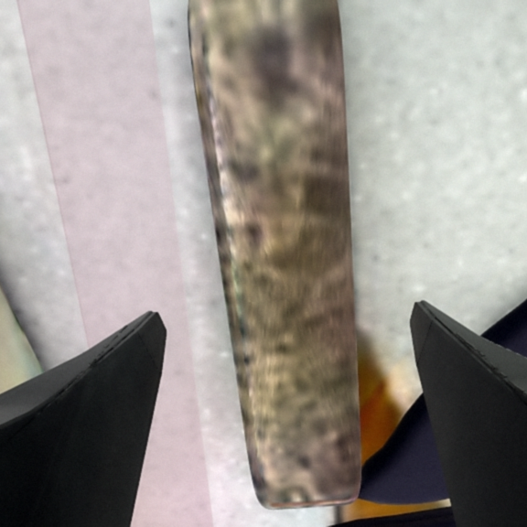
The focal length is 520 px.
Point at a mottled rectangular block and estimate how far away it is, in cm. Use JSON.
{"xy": [288, 47], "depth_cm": 16.6}
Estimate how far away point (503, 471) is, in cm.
9.2
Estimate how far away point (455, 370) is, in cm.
11.5
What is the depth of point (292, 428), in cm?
22.1
